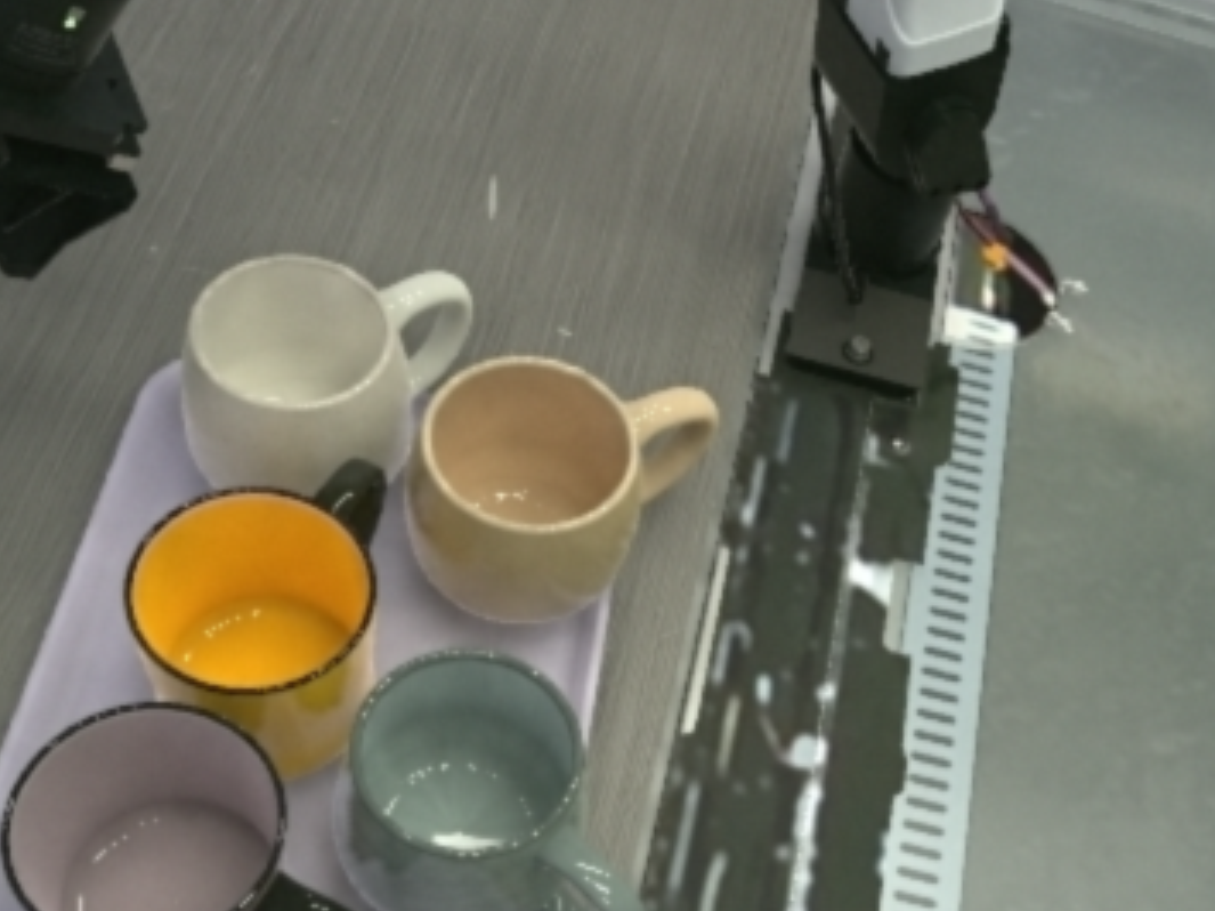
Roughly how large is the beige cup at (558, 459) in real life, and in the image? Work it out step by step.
Physical span ≈ 10.6 cm
Edge pixels: (525, 623), (577, 367)
Span in the image = sqrt((577 - 525)^2 + (623 - 367)^2) = 261 px
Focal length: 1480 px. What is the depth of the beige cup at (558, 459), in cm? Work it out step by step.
Depth = focal length * physical span / span in the image = 1480 * 10.6 / 261 = 60.1 cm
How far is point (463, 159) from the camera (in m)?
0.768
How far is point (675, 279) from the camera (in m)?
0.754
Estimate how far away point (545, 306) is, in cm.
73.0
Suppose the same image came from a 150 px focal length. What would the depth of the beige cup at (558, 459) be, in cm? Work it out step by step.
Depth = focal length * physical span / span in the image = 150 * 10.6 / 261 = 6.1 cm
